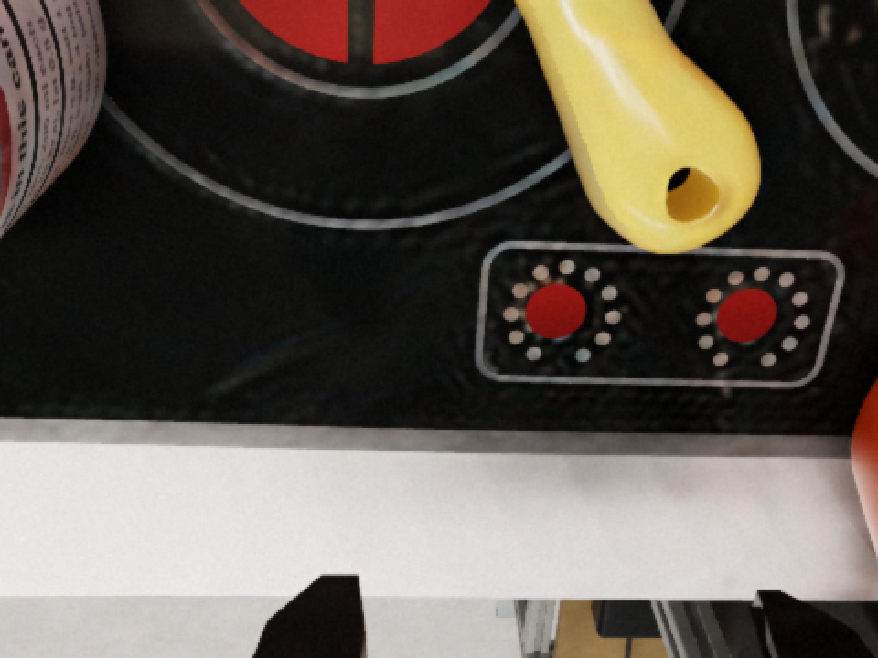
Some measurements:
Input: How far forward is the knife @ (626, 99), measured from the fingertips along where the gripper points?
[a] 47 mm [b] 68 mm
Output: a
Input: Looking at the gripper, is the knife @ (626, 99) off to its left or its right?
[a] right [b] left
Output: a
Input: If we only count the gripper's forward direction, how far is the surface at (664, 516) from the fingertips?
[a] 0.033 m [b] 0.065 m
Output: b
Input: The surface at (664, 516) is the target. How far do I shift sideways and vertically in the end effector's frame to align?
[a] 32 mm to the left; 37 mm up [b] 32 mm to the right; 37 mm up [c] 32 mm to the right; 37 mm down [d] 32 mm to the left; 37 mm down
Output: c
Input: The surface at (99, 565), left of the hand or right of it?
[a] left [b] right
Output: a
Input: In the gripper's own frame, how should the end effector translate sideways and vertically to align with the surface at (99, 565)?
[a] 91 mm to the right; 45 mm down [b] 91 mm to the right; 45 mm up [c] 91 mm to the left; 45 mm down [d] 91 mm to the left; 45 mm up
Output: c
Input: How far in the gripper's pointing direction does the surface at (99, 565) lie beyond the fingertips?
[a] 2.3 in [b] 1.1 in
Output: a
